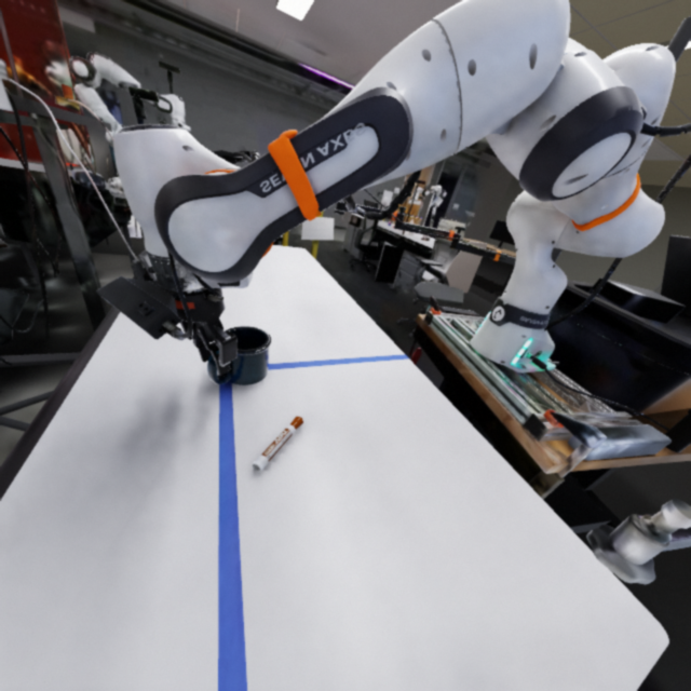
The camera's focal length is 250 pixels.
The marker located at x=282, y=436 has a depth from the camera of 0.44 meters.
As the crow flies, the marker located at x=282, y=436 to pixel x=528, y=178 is 0.50 meters.
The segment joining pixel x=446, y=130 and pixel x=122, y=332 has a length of 0.76 meters.
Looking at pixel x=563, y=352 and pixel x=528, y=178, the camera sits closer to pixel x=528, y=178.
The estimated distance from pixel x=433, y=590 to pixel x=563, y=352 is 0.73 meters.
